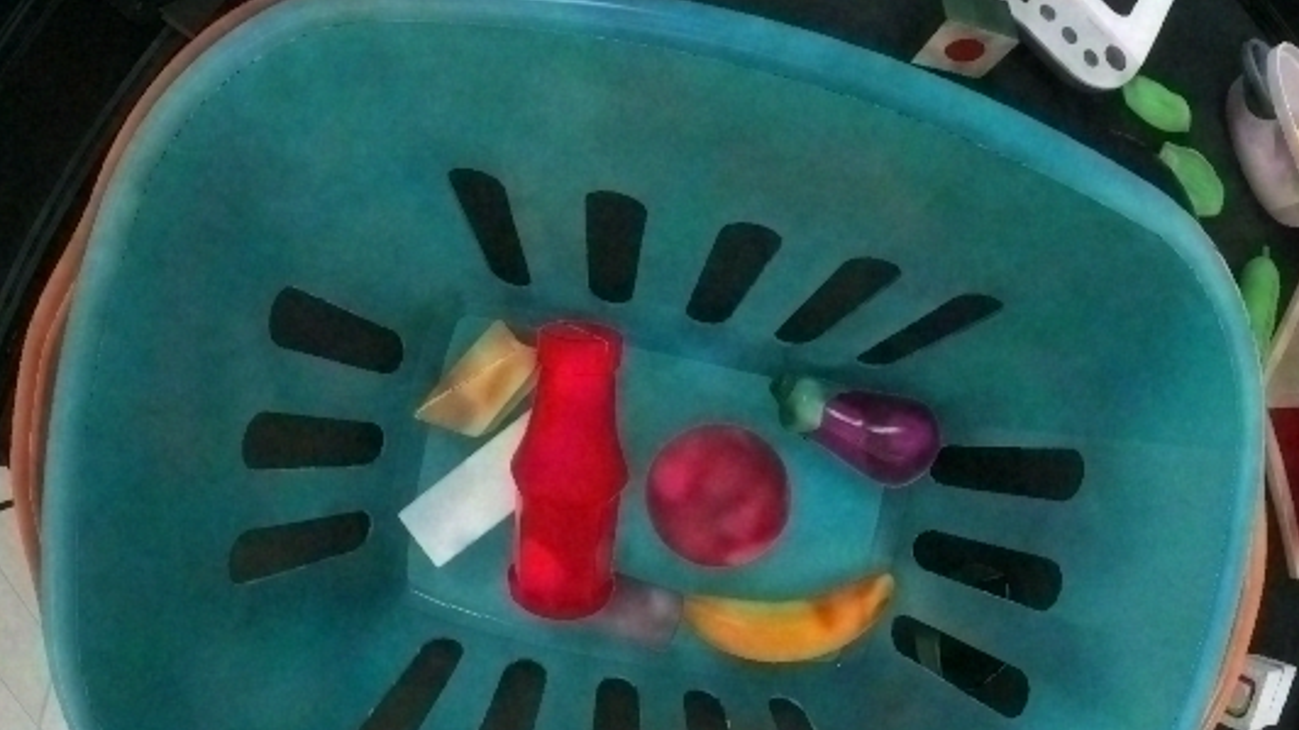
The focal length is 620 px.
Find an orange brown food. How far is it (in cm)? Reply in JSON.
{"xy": [733, 621], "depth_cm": 18.9}
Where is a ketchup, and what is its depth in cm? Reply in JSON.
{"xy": [582, 440], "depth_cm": 14.2}
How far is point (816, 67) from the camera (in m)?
0.089
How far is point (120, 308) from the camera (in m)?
0.088
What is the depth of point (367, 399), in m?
0.180
